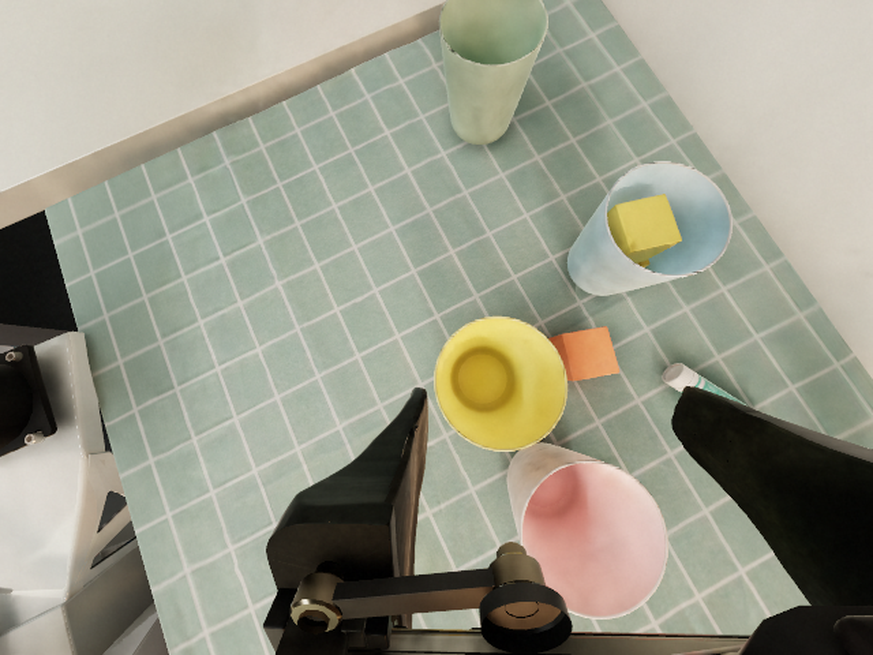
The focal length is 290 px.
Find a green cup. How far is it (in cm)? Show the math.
Pixel: (480, 78)
Edges: (444, 72), (530, 72)
Size in the image = 530 - 444 = 86 px
Real size: about 6.4 cm
Distance = focal length * real size / size in the image = 290 * 6.4 / 86 = 21.6 cm
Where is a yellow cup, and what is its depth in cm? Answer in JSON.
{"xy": [483, 382], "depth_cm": 24.0}
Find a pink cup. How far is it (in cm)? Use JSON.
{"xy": [553, 496], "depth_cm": 22.5}
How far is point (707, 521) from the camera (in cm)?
22.2
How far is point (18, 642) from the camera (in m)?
0.286
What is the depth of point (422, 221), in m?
0.269
